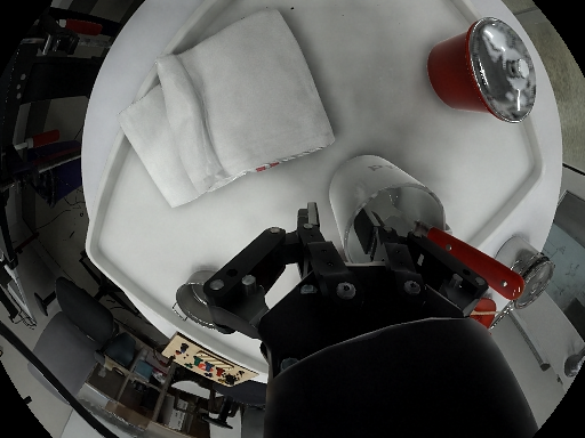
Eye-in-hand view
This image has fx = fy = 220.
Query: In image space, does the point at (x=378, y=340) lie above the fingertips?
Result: No.
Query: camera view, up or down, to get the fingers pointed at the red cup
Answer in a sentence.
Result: Nudge it up.
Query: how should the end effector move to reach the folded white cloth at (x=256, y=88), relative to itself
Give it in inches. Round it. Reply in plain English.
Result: To get to the folded white cloth: 3 in to the left, 4 in up and 2 in forward.
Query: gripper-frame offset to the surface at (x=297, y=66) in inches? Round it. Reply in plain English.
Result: 1 in to the left, 5 in up and 2 in forward, gripper frame.
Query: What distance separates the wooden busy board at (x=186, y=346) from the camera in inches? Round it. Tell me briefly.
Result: 14 in from the camera.
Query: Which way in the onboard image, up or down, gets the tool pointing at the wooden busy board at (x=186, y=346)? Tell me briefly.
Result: Down, toward the wooden busy board at (x=186, y=346).
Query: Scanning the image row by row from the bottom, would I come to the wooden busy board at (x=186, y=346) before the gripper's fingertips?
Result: Yes.
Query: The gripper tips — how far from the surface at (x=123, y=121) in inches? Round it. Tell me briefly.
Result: Looks like 9 in.
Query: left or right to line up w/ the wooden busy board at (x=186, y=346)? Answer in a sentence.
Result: Pretty sure it's left.
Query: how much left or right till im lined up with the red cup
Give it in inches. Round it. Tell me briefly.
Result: Just about 4 in to the right.
